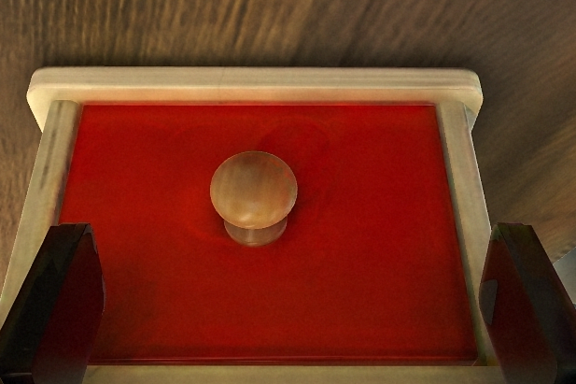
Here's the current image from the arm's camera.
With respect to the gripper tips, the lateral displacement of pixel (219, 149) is 0.8 inches left.
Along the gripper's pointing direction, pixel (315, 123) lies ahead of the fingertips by 2.8 inches.
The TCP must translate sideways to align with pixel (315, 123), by 0.3 inches right.
